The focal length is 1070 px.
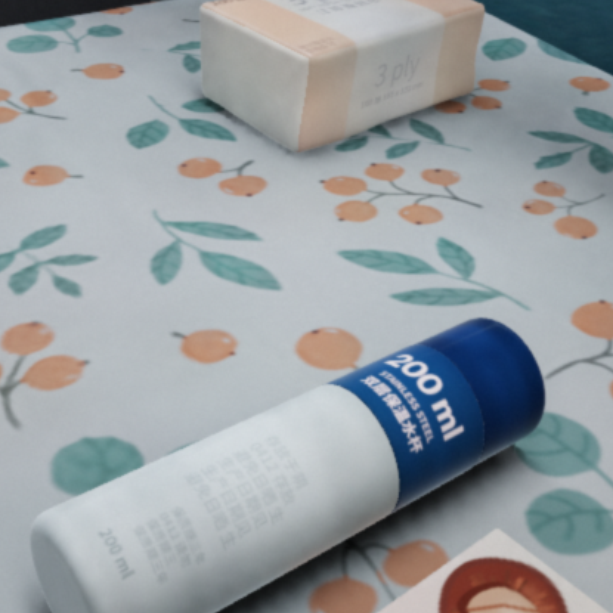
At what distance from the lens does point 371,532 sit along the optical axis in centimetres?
35.2

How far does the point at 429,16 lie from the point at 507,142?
8.2 cm

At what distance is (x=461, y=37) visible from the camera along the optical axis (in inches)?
24.32

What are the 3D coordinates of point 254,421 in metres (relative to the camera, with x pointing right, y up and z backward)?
(-0.016, -0.035, -0.327)

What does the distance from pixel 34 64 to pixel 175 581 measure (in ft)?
1.475

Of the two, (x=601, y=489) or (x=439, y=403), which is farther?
(x=601, y=489)

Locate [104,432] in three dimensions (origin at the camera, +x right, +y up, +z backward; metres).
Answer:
(-0.073, -0.045, -0.387)

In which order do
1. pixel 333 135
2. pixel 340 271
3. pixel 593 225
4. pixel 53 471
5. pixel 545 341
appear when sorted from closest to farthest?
pixel 53 471, pixel 545 341, pixel 340 271, pixel 593 225, pixel 333 135

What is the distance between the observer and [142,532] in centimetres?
28.7

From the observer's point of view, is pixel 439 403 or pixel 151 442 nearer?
pixel 439 403

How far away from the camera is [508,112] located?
0.634m

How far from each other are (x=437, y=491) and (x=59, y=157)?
0.294 m

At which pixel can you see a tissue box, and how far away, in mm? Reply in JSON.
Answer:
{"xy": [306, 95], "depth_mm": 553}

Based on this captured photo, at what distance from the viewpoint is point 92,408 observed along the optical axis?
0.397m

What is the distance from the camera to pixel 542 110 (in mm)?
640

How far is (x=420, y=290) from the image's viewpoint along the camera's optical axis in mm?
473

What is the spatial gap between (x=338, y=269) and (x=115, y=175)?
137 millimetres

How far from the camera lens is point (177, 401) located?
40.3 centimetres
